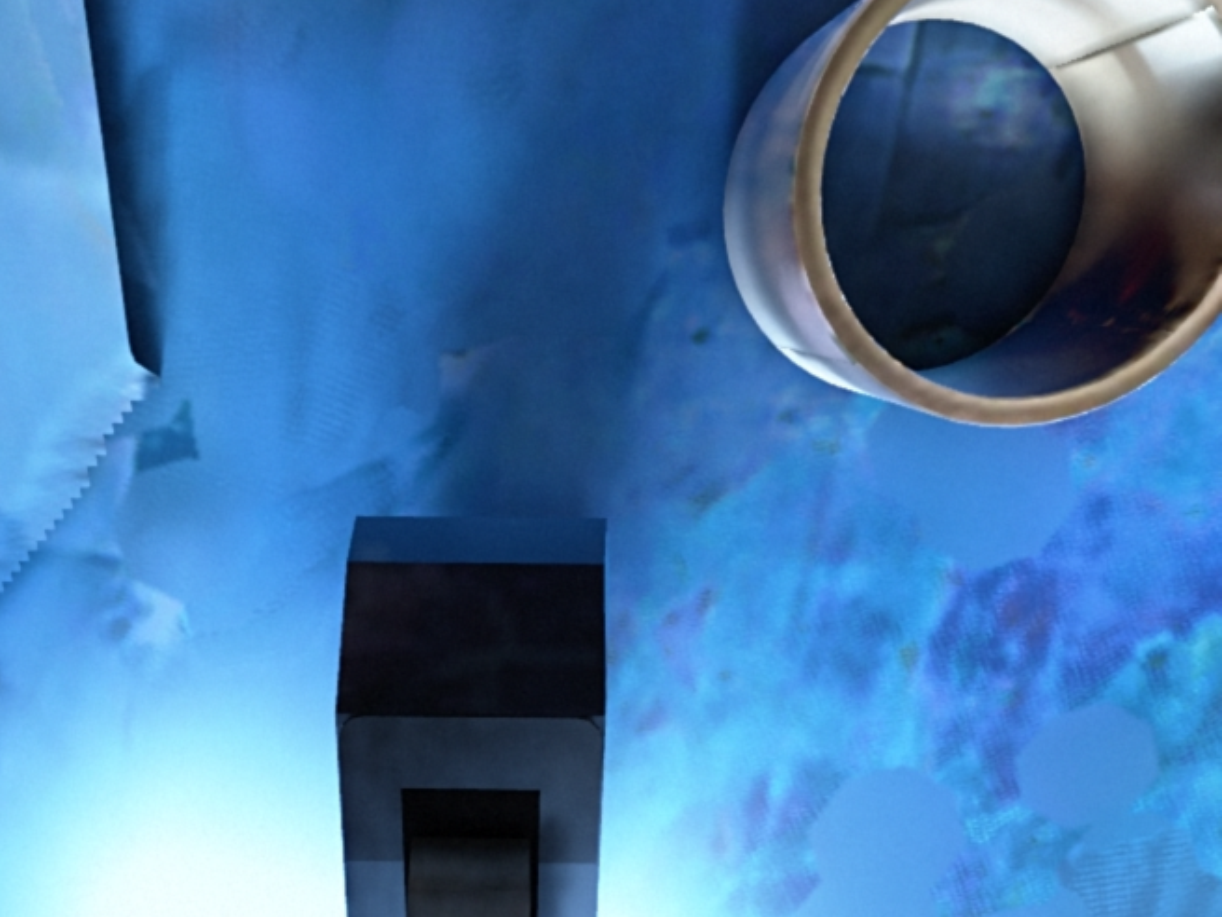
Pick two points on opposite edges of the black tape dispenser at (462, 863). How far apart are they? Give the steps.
True span ≈ 4.2 cm
Edges: (342, 862), (599, 866)
Span in the image = √((599 − 342)² + (866 − 862)²) = 257 px
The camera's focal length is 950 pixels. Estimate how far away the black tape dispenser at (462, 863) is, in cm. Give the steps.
Depth = focal length × true span ÷ span in the image = 950 × 4.2 ÷ 257 = 15.5 cm
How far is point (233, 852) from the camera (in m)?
0.25
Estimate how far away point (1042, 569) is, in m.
0.23
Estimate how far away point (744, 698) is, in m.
0.24
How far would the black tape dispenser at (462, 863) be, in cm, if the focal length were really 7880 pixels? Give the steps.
Depth = focal length × true span ÷ span in the image = 7880 × 4.2 ÷ 257 = 128.8 cm
